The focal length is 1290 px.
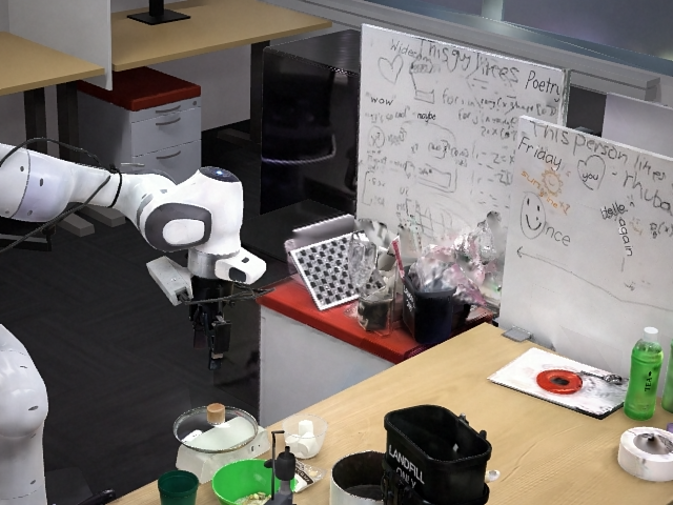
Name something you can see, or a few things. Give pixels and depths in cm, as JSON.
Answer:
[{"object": "white rectangular slab", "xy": [599, 391], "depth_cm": 289.5}, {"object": "glass lid", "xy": [209, 428], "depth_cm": 253.8}, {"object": "landfill bin", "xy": [404, 492], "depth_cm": 213.5}]

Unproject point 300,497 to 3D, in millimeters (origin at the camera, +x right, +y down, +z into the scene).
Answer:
(-70, 471, 2482)

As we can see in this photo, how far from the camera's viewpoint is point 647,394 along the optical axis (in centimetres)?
276.7

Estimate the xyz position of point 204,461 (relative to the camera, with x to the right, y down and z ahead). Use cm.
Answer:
(-25.4, 40.2, 248.5)

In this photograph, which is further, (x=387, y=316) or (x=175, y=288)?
(x=387, y=316)

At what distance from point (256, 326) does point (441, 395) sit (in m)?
1.33

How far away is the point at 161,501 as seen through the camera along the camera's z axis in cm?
236.3

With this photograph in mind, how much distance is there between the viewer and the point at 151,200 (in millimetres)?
2097

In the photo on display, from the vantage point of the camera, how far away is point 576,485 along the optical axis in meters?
2.56

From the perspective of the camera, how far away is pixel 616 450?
268.4 centimetres

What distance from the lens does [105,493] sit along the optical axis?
2436 mm

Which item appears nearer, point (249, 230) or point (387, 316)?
point (387, 316)

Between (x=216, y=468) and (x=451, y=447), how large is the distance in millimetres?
520

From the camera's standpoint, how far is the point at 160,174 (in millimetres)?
2182

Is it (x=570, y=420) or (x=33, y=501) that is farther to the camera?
(x=570, y=420)

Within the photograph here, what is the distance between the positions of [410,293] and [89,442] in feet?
3.96

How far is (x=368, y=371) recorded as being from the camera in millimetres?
3553

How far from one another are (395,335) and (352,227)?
75.9 centimetres
